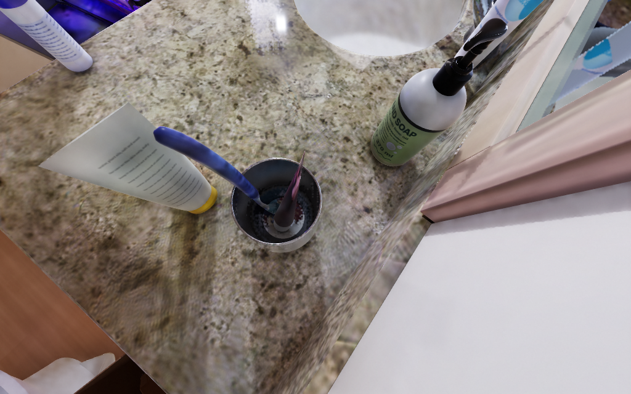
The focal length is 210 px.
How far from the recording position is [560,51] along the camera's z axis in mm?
218

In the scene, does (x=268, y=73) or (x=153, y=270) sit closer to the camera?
(x=153, y=270)

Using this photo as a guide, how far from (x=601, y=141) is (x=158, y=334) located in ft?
1.265

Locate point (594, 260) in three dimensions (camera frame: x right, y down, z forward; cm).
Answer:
(11.0, 2.5, 8.1)

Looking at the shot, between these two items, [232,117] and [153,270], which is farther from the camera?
[232,117]

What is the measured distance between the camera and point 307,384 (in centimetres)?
17.4

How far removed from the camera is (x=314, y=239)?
0.282 metres

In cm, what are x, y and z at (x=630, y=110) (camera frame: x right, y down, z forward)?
(13.4, -3.7, 8.8)

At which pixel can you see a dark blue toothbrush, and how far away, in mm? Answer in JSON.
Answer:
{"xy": [166, 138], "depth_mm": 104}

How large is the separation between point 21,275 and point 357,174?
1.612 meters

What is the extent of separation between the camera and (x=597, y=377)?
0.062m

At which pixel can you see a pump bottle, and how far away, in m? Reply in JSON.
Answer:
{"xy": [413, 122], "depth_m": 0.221}

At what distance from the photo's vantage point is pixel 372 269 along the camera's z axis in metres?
0.223

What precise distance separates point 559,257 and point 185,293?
0.324 metres

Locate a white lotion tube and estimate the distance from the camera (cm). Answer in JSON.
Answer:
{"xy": [116, 158], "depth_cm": 14.8}

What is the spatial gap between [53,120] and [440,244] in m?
0.515

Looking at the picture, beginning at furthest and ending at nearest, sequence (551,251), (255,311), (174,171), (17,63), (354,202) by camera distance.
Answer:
1. (17,63)
2. (354,202)
3. (255,311)
4. (174,171)
5. (551,251)

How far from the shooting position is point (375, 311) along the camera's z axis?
193 mm

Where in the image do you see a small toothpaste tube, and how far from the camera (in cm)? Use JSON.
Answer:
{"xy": [282, 212], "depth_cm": 21.3}

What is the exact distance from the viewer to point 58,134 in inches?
11.36

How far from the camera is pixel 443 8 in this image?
538 mm
